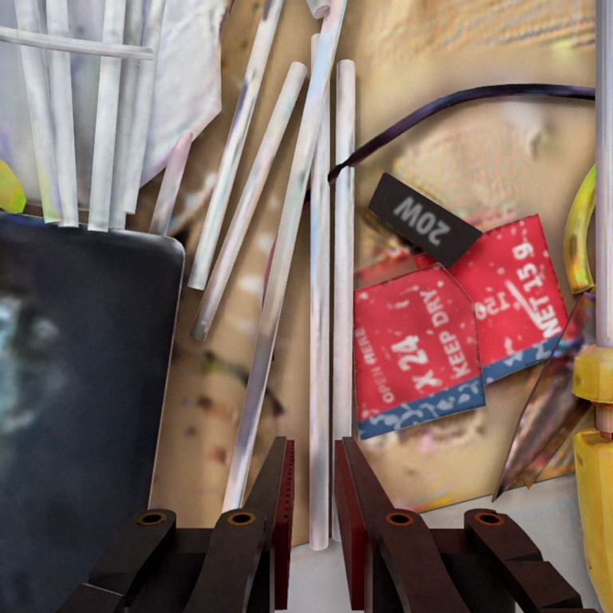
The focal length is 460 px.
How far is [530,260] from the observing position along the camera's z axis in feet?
0.630

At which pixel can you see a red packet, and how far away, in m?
(437, 341), 0.189 m

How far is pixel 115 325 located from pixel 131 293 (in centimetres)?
1.3

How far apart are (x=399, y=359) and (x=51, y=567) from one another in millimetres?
148

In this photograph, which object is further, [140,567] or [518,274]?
[518,274]

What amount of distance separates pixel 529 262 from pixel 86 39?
0.652 feet

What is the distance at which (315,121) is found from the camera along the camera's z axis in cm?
18.4

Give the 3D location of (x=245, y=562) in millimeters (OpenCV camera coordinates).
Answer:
(-11, 46, 84)

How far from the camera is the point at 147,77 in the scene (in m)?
0.179

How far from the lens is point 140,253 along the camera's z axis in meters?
0.179

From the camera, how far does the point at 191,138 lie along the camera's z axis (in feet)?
0.614

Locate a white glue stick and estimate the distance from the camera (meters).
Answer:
(322, 269), 0.188 meters

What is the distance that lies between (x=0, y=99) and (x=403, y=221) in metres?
0.166

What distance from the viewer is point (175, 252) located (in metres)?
0.183

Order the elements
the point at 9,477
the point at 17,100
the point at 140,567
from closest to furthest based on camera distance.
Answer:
the point at 140,567 → the point at 9,477 → the point at 17,100

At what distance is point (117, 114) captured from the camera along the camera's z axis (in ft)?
0.582

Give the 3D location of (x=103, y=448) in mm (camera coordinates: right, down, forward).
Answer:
(-74, 52, 169)

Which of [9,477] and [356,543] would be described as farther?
[9,477]

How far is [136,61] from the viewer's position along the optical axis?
179 millimetres
